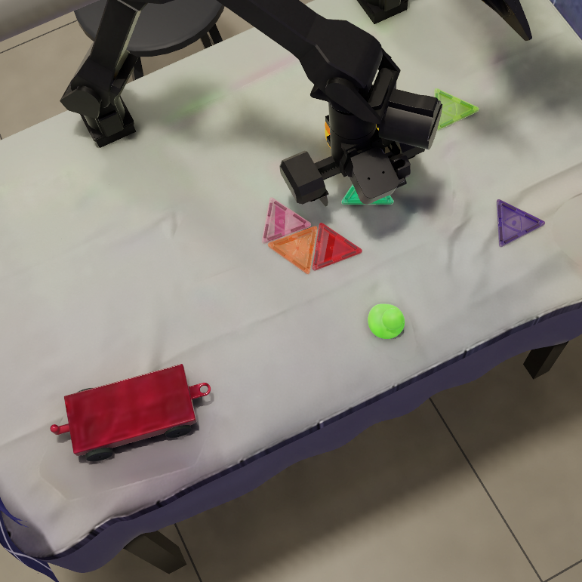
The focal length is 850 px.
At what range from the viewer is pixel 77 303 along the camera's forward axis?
1152 millimetres

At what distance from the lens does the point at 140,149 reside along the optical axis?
124.8 centimetres

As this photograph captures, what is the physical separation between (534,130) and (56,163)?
695mm

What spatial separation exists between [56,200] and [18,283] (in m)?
0.135

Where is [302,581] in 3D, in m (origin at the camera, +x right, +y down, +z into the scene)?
(0.023, 0.582, 1.688)

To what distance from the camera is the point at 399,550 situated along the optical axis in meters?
1.701

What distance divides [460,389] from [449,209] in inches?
29.44

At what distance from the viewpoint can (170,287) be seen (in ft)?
3.783

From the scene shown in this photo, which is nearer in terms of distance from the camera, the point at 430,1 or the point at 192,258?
the point at 192,258

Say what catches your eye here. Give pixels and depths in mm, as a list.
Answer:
- pink triangle tile (289, 220): 1178 mm
- red triangle tile (330, 253): 1154 mm
- orange triangle tile (303, 240): 1164 mm
- purple triangle tile (522, 223): 1155 mm
- red toy cart (173, 413): 1036 mm

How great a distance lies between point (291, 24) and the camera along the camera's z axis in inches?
35.39

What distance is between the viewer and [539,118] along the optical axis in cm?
123.0

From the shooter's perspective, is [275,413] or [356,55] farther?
[275,413]

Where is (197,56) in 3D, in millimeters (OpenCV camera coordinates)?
(-144, -360, 1314)

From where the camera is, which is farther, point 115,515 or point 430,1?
point 430,1

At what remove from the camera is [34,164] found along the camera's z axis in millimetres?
1249

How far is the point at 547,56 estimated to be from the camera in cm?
127.4
